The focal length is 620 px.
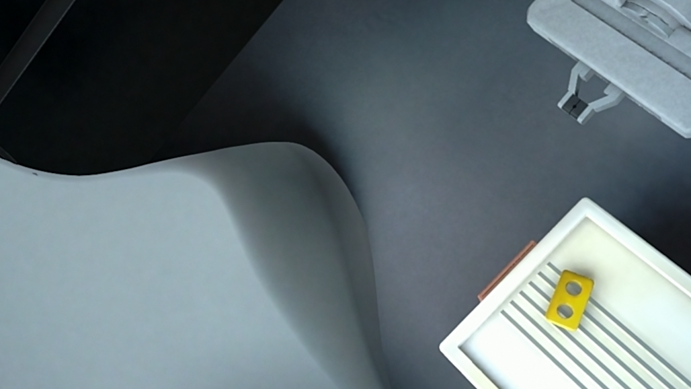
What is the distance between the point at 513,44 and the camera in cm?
79.9

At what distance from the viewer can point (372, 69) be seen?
2.786 feet

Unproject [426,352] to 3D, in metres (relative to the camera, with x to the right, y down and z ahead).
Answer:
(0.090, 0.175, 0.695)

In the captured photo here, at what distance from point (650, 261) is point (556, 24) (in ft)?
0.808

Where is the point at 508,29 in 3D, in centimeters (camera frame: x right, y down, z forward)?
(21.4, -21.6, 80.9)

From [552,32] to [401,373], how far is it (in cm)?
39.4

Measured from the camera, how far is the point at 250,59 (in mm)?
918

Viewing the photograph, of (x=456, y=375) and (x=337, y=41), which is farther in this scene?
(x=337, y=41)

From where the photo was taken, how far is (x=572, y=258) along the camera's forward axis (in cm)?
52.9

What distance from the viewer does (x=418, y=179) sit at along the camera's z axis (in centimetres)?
77.2

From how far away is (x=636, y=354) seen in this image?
1.605ft

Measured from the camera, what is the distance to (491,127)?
0.767 meters

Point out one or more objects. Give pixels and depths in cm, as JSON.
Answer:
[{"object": "yellow block", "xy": [579, 308], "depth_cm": 49.8}, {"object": "cabinet", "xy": [488, 288], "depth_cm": 53.9}]

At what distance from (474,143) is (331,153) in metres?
0.187

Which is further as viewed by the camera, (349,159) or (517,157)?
(349,159)

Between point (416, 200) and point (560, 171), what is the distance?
17.3 centimetres

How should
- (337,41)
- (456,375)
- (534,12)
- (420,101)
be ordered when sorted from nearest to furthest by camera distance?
(534,12)
(456,375)
(420,101)
(337,41)

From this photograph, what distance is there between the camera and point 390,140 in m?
0.802
